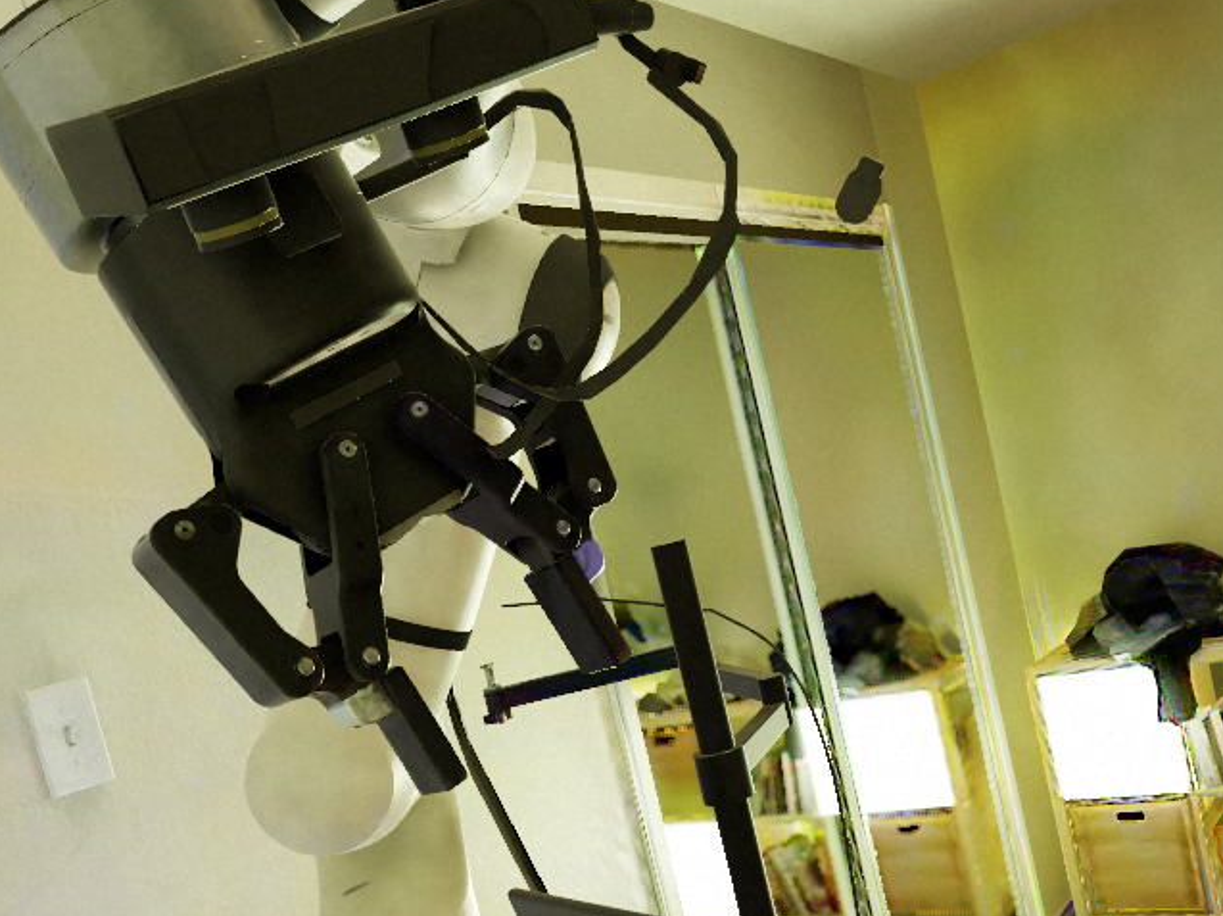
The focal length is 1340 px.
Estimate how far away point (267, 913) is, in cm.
172.0
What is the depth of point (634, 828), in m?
2.36
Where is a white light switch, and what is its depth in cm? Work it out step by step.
Position in the image: (52, 724)
Opposite edges: (52, 683), (82, 789)
Span in the image = √((82 − 52)² + (789 − 683)²) = 110 px
Real span ≈ 12.5 cm
Depth = focal length × real span ÷ span in the image = 1340 × 12.5 ÷ 110 = 152.3 cm
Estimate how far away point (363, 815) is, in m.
0.83
